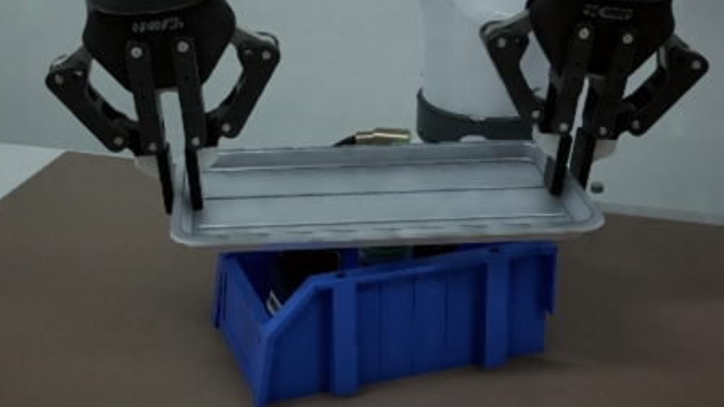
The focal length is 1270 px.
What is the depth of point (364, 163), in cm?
80.0
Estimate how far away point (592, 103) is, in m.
0.746
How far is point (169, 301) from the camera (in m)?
0.817
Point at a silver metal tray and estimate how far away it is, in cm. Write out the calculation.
Pixel: (415, 197)
Endpoints: (172, 202), (582, 187)
Apparent span = √((582 − 172)² + (202 − 187)²) = 410 px
True span ≈ 23.6 cm
Distance from the camera = focal length × true span / apparent span = 1270 × 23.6 / 410 = 73.1 cm
